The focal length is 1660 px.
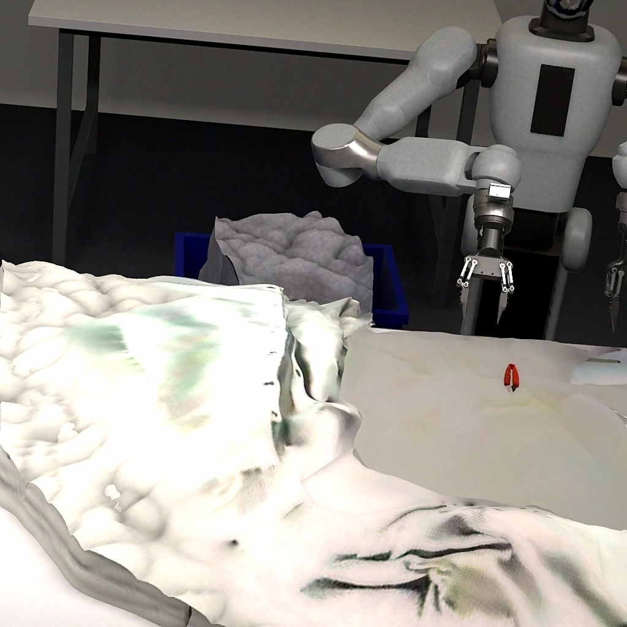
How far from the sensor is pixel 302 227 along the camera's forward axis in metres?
4.476

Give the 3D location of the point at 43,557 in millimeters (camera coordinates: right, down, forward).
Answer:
(-407, 368, 2501)

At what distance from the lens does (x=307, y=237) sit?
14.532 ft

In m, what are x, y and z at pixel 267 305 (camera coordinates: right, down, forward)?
(-0.085, -0.014, 3.080)

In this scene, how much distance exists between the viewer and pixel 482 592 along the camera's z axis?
2485 millimetres

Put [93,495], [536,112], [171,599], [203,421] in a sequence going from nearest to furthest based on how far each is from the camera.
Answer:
[171,599]
[93,495]
[203,421]
[536,112]

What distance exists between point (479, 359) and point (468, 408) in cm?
19.1

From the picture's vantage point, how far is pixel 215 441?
271.9cm

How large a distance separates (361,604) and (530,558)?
0.968ft

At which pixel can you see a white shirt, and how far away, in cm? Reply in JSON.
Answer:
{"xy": [536, 457], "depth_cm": 284.8}

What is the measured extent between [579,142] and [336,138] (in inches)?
20.74

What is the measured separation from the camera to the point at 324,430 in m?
2.827

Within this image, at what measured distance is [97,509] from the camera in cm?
252.1

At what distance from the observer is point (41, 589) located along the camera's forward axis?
2.432 m

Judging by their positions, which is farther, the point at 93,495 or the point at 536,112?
the point at 536,112

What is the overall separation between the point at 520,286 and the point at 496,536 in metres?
1.127

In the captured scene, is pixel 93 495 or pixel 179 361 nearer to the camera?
pixel 93 495

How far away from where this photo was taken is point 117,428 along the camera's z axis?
2699 mm
